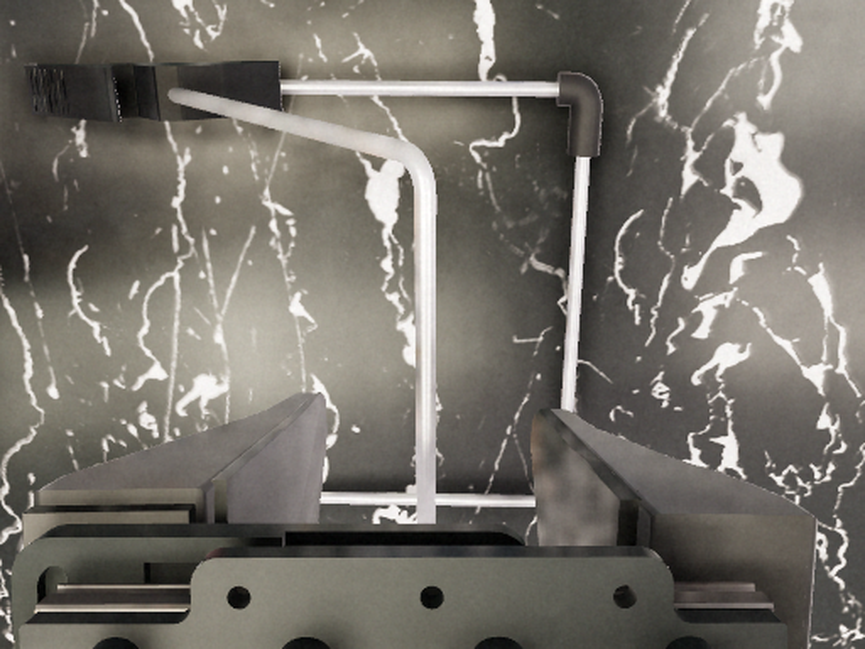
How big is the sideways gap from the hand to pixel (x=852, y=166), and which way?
0.138 metres to the right
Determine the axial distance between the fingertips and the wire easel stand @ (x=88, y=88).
0.064 metres
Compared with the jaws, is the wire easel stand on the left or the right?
left
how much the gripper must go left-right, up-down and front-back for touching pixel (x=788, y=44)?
0.111 metres to the right, 0.113 metres up and 0.086 metres forward
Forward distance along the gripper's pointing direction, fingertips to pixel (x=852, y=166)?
0.096 metres
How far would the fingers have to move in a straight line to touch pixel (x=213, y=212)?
0.138 metres
